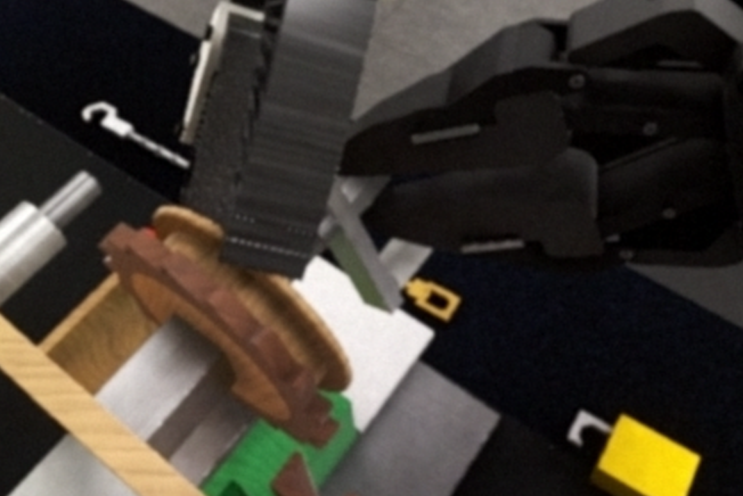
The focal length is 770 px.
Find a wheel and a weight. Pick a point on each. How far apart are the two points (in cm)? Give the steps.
Wheel: pixel (294, 364), depth ≈ 21.7 cm
Weight: pixel (654, 482), depth ≈ 41.2 cm
Offset across the image ≈ 21.3 cm
Depth offset = 41.2 − 21.7 = 19.5 cm
Distance = √(offset across the image² + depth offset²) = √(21.3² + 19.5²) = 28.9 cm
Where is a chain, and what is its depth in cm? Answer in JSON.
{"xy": [111, 124], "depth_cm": 61.1}
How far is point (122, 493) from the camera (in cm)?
35.1
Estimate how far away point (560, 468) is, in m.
0.44
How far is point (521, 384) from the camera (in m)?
0.47
